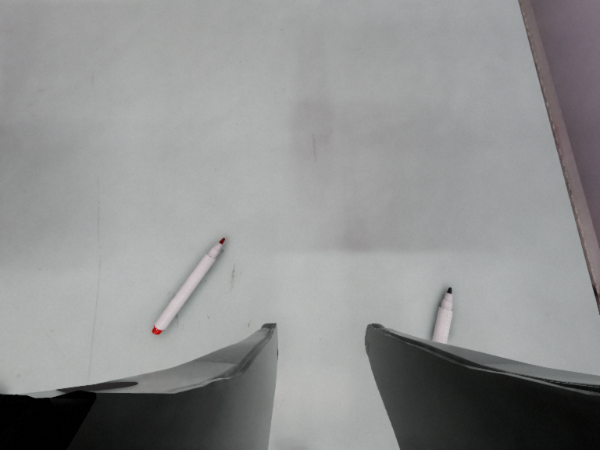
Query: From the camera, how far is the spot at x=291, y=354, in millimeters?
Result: 164 millimeters
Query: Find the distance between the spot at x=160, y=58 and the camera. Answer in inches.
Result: 8.5 inches
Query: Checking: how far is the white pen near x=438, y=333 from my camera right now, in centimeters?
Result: 16.1 centimeters
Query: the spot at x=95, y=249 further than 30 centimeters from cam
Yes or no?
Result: no
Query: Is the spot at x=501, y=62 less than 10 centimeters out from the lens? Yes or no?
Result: no
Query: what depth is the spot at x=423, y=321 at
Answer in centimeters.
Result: 16.9 centimeters
